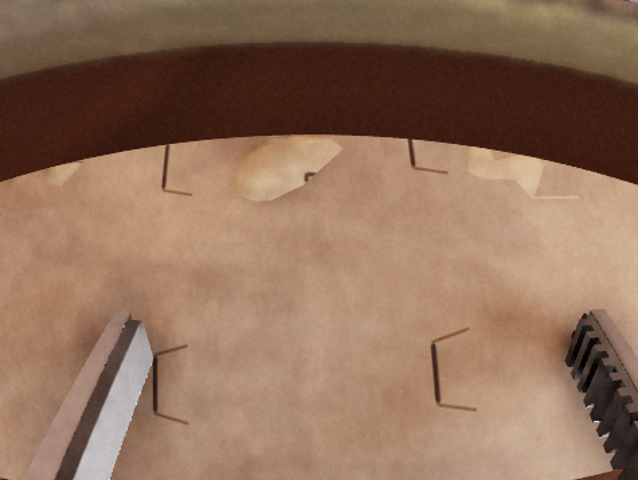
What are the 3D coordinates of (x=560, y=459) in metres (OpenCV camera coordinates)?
(0.053, 0.049, 0.097)

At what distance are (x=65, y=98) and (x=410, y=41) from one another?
17 millimetres

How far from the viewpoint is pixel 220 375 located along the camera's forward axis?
112 mm

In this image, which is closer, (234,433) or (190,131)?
(190,131)

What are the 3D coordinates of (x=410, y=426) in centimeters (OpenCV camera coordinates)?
(1.9, 4.1, 10.4)

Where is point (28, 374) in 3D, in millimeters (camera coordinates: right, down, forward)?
(-77, 36, 117)

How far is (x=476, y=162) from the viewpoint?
120 mm

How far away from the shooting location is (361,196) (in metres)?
0.121

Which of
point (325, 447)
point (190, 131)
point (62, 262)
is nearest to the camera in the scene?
point (190, 131)

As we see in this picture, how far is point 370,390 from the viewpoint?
0.107 meters

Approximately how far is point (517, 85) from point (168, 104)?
0.018m

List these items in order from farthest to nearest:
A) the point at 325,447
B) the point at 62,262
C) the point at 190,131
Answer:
the point at 62,262
the point at 325,447
the point at 190,131

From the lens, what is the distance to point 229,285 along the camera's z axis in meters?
0.118

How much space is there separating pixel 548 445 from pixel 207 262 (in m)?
0.090

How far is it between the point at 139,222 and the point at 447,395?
8.7 centimetres

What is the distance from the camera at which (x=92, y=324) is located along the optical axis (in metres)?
0.119

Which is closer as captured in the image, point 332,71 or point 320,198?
point 332,71

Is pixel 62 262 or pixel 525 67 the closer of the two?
pixel 525 67

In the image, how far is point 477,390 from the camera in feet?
0.342

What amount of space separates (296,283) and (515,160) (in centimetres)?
6.1

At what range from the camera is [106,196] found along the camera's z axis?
0.427 feet

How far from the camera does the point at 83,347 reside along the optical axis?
11.8 centimetres

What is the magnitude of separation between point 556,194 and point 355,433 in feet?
0.244
